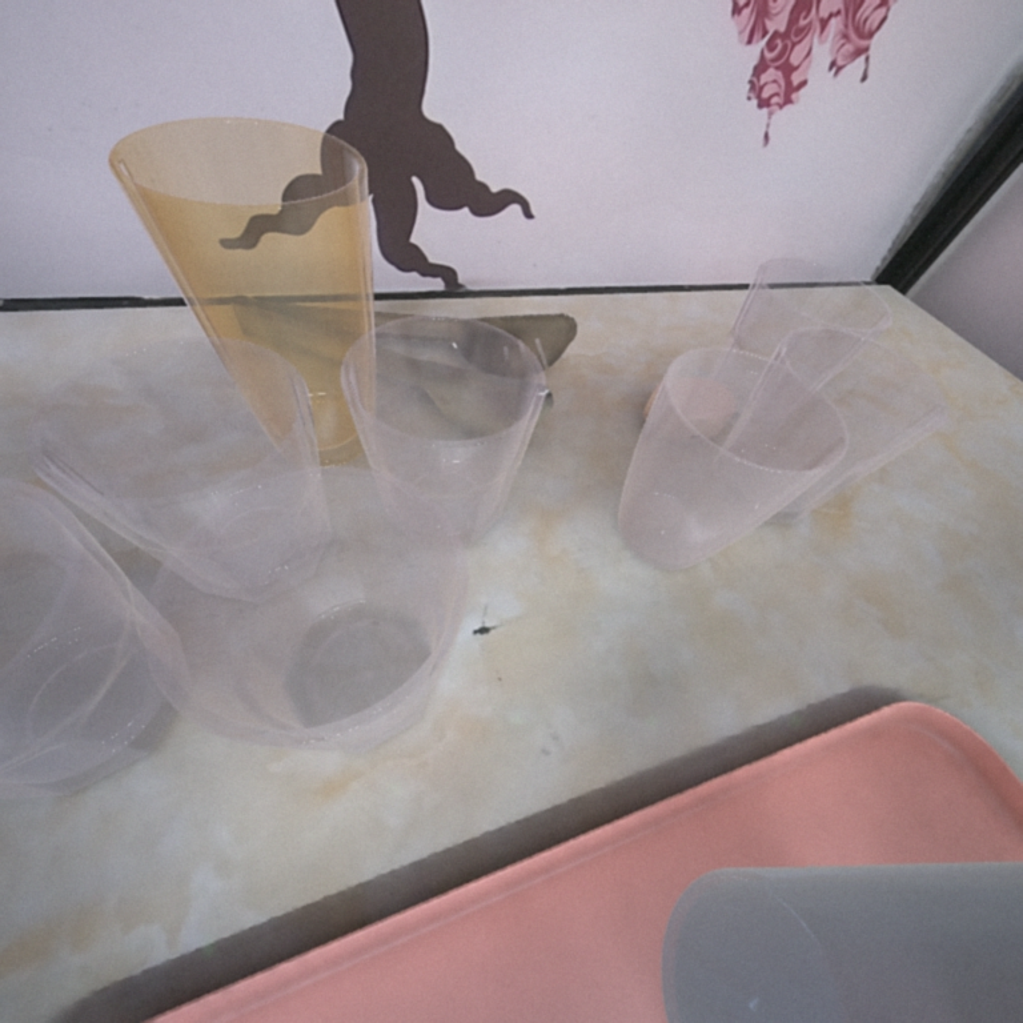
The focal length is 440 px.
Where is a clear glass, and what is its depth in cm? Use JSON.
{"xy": [296, 628], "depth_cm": 18.8}
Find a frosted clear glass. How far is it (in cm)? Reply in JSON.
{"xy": [683, 501], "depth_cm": 19.3}
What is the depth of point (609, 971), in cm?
15.0
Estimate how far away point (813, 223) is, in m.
0.493
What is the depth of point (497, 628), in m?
0.218
